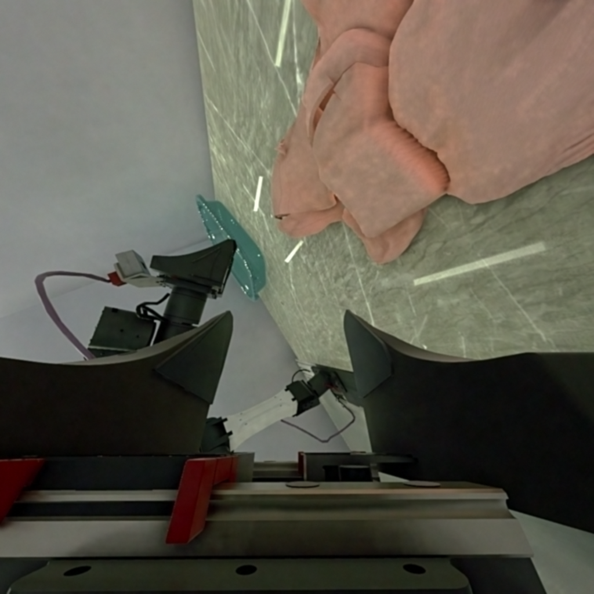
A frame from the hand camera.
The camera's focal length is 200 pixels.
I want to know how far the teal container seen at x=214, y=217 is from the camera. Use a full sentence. From where the picture was taken, the teal container seen at x=214, y=217 is about 56.8 centimeters away.
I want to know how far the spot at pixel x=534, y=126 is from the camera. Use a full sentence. From where the picture was taken, the spot at pixel x=534, y=126 is about 9.7 centimeters away.
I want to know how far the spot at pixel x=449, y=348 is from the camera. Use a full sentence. From where the picture was taken, the spot at pixel x=449, y=348 is about 23.8 centimeters away.
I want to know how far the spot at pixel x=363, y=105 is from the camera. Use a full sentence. From where the picture was taken, the spot at pixel x=363, y=105 is about 13.6 centimeters away.
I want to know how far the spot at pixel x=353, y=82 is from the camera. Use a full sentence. From where the picture was taken, the spot at pixel x=353, y=82 is about 12.8 centimeters away.
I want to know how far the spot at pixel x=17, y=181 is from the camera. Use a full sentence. From where the picture was taken, the spot at pixel x=17, y=181 is about 39.1 centimeters away.
